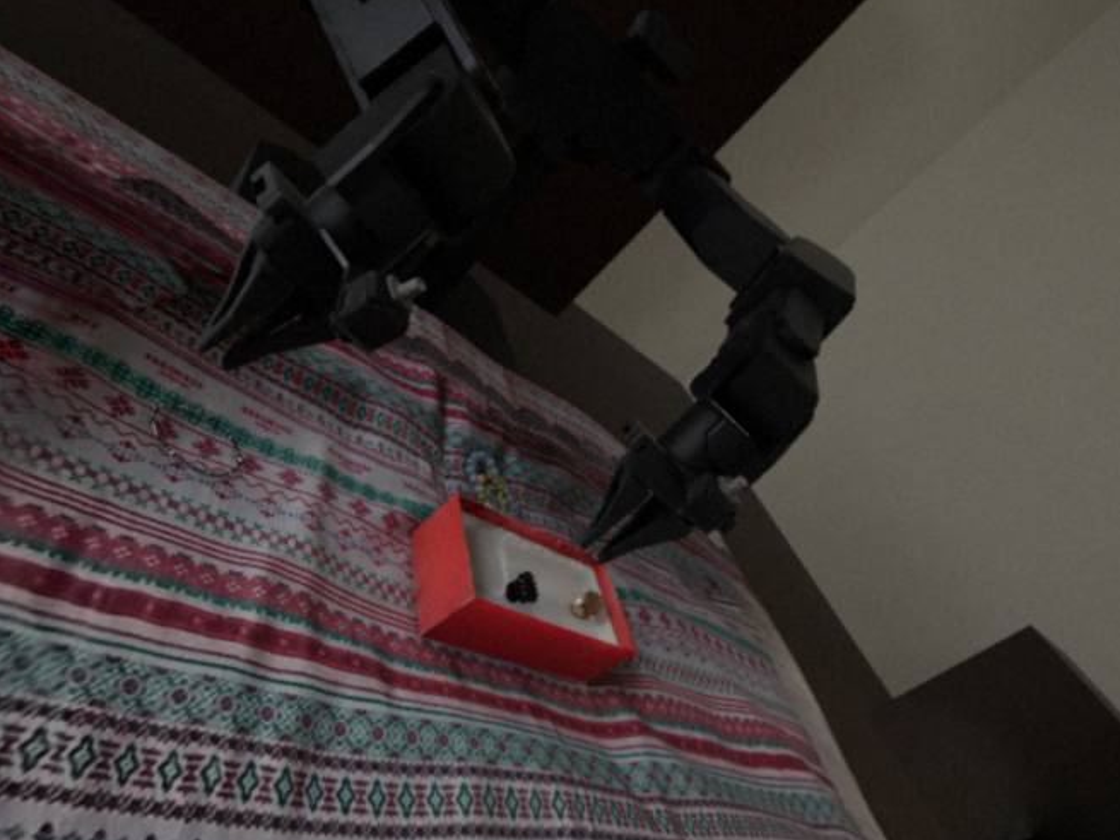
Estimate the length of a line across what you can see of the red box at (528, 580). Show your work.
Actual size ≈ 10.9 cm
Edges: (506, 660), (542, 532)
Apparent size = √((542 − 506)² + (660 − 532)²) = 133 px
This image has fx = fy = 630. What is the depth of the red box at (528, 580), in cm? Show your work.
Distance = focal length × actual size ÷ apparent size = 630 × 10.9 ÷ 133 = 51.6 cm
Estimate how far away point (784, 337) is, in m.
0.490
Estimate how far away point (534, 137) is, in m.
1.043
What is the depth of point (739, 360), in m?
0.456
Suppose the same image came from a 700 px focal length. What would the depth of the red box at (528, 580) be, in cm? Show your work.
Distance = focal length × actual size ÷ apparent size = 700 × 10.9 ÷ 133 = 57.4 cm
